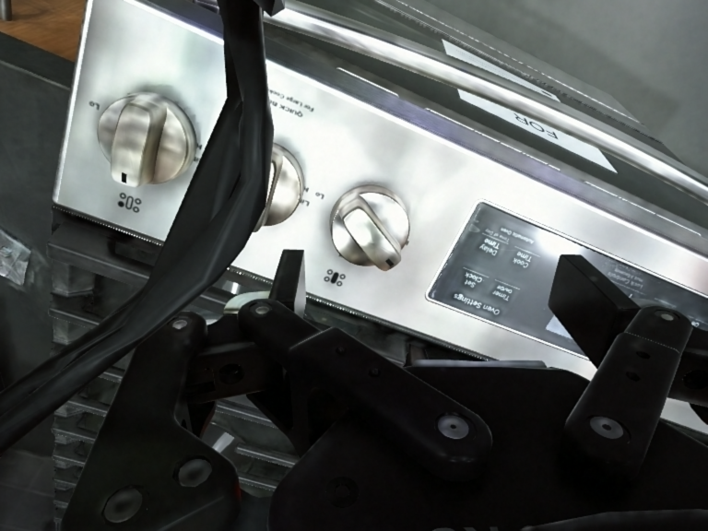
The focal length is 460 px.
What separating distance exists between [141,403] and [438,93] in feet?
1.553

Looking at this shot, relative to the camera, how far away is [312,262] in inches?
12.22

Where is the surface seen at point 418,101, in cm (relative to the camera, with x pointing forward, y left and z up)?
(40.0, -5.6, 14.3)

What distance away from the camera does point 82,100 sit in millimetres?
264

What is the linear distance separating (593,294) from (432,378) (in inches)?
2.79

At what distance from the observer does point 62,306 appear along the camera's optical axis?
32.2cm

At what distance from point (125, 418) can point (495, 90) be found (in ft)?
1.200

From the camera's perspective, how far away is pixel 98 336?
0.080 metres

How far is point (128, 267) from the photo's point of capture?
11.43 inches

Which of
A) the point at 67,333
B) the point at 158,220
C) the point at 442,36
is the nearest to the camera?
the point at 158,220

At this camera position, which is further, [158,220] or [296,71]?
[158,220]

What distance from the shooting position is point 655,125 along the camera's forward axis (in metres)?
1.160

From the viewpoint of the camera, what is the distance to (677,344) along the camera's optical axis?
10.4 cm

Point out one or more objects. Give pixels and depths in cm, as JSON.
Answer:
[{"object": "stove knob", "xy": [359, 218], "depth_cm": 26.1}]

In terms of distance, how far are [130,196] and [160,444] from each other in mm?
251

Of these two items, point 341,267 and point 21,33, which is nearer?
point 341,267

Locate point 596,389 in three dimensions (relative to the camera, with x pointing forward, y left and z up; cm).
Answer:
(8.3, -4.4, -2.3)

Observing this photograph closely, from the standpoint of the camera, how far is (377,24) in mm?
614
